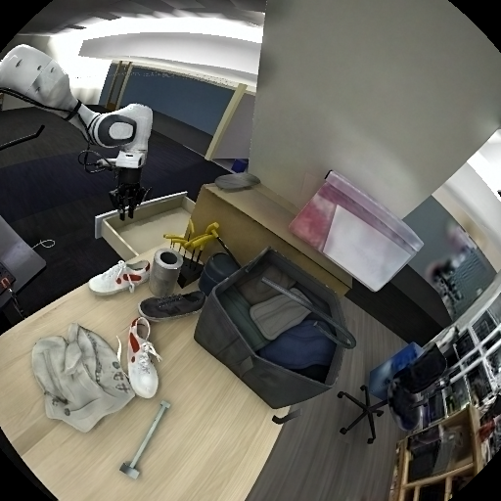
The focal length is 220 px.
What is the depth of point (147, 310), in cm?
63.3
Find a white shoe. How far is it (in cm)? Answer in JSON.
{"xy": [140, 356], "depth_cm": 48.5}
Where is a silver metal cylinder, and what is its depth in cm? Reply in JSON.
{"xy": [166, 256], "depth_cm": 72.5}
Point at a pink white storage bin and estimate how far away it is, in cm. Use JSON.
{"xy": [387, 255], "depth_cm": 68.5}
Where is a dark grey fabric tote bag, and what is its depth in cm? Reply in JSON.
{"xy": [251, 311], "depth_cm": 53.7}
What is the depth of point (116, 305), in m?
0.622
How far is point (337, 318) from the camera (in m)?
0.640
